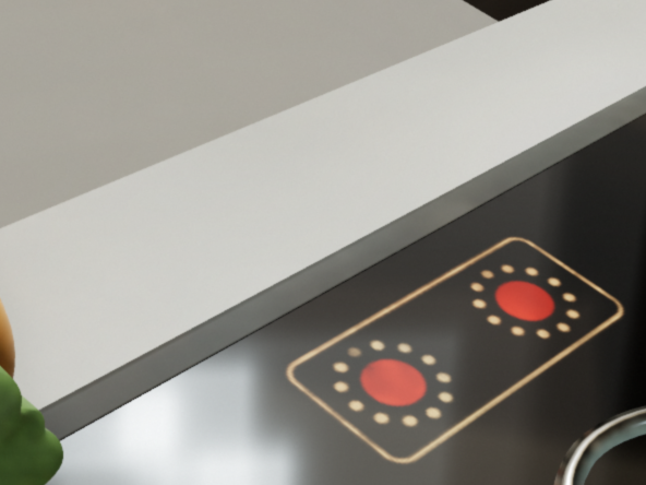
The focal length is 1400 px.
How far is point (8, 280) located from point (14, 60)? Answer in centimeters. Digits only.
30.1

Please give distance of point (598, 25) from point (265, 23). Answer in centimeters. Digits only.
24.7

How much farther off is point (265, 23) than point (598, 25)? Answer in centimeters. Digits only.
22.6

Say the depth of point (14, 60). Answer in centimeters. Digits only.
53.8

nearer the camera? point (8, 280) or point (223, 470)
point (223, 470)

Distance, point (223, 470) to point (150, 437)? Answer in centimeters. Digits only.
1.3

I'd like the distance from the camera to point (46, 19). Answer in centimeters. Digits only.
56.5

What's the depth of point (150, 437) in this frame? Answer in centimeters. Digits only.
22.2

